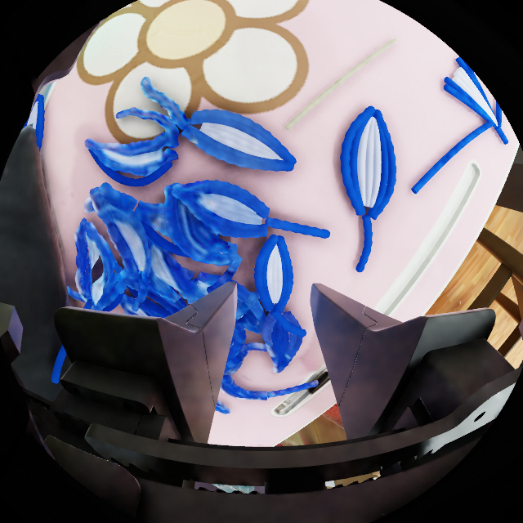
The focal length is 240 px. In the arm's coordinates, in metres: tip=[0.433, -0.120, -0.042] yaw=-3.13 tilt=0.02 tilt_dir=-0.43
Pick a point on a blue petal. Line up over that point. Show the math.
Blue petal: pixel (277, 287)
Where the gripper would land: (272, 267)
Error right in the picture: about 0.004 m
Error up in the picture: about -0.014 m
Picture right, in the arm's axes = (cos(yaw), sin(yaw)) = (cos(-3.13), sin(-3.13)) = (-1.000, -0.012)
Picture up, in the arm's axes = (-sin(yaw), cos(yaw)) = (0.012, -1.000)
Move = error right * picture right + error up * picture up = 0.004 * (-1.000, -0.012) + (-0.014) * (0.012, -1.000) = (-0.004, 0.014) m
New position = tip + move = (0.433, -0.120) + (-0.004, 0.014) = (0.429, -0.106) m
Length of the move = sqrt((-0.004)^2 + 0.014^2) = 0.015 m
Already lined up (within 0.02 m)? 0.015 < 0.02, so yes
